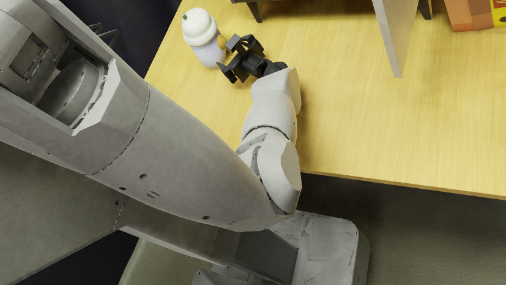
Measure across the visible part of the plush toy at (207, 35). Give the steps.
Actual span ≈ 9.8 cm
Edges: (190, 46), (218, 30)
Apparent span = √((218 - 190)² + (46 - 30)²) = 32 px
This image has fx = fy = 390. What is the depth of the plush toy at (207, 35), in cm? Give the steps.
Distance = focal length · actual span / apparent span = 390 · 9.8 / 32 = 119.4 cm
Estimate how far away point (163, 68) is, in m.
1.355
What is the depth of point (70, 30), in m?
0.332
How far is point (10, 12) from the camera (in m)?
0.290
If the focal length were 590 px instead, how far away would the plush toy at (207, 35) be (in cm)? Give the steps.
Distance = focal length · actual span / apparent span = 590 · 9.8 / 32 = 180.7 cm
